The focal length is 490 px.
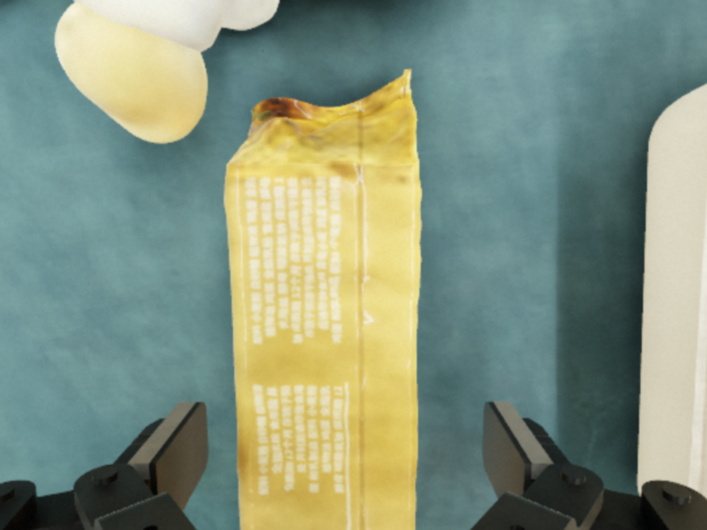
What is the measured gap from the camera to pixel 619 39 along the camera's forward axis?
161mm

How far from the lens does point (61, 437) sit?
0.620ft

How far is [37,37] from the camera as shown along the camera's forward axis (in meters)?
0.17

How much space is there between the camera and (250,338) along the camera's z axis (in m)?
0.13

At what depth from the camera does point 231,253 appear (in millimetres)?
127

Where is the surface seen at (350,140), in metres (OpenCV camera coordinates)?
(-0.001, -0.033, 0.131)

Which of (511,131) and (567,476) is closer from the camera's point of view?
(567,476)

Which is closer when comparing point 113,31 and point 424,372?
point 113,31

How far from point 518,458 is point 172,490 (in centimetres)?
8.6

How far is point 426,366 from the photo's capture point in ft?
0.59

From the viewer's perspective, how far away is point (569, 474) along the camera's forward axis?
0.10 metres

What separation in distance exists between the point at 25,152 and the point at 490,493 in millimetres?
209

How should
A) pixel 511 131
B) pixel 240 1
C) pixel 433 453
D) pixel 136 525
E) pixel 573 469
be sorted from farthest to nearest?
pixel 433 453 > pixel 511 131 > pixel 240 1 > pixel 573 469 > pixel 136 525

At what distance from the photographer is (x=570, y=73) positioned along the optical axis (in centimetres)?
16.3

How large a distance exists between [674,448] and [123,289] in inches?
7.57

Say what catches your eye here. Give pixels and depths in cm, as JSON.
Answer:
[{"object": "gold biscuit packet", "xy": [333, 357], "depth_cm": 12.9}]

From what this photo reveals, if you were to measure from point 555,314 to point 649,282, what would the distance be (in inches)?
1.25

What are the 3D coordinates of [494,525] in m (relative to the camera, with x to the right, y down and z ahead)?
(0.024, 0.044, 0.083)
